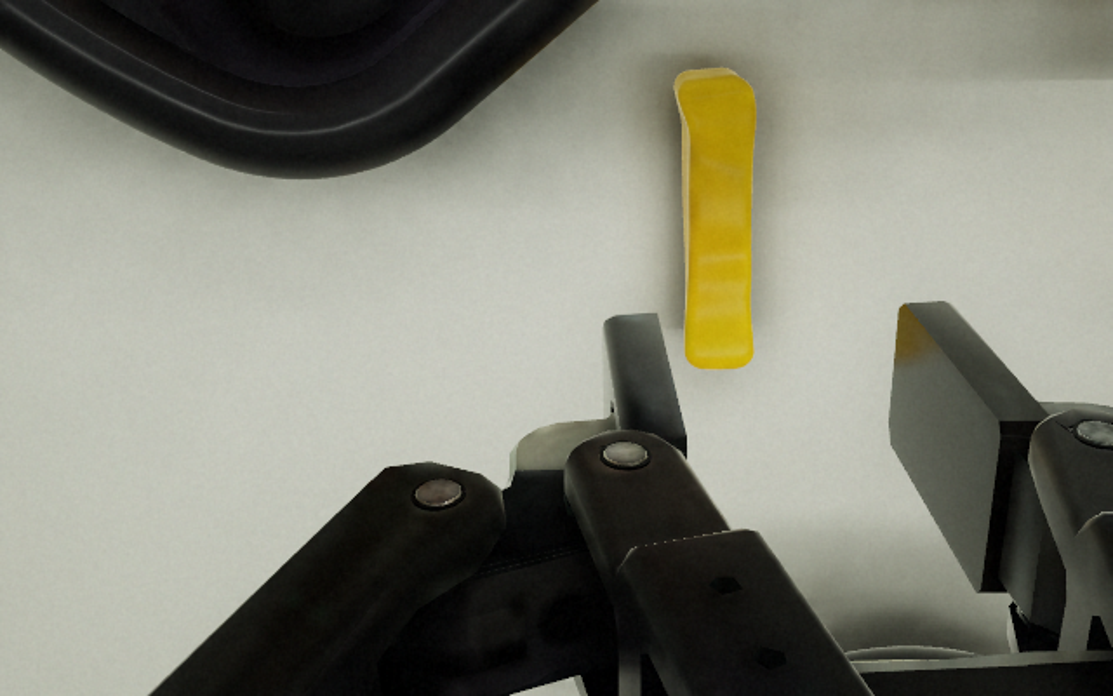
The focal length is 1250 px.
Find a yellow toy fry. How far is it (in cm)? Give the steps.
Pixel: (699, 94)
Endpoints: (713, 68), (725, 368)
Size in pixels = sqrt((725 - 713)^2 + (368 - 68)^2) = 300 px
Real size ≈ 5.1 cm
Distance = focal length * real size / size in pixels = 1250 * 5.1 / 300 = 21.2 cm
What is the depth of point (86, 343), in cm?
22.7
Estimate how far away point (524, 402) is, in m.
0.235
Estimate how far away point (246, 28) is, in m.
0.199
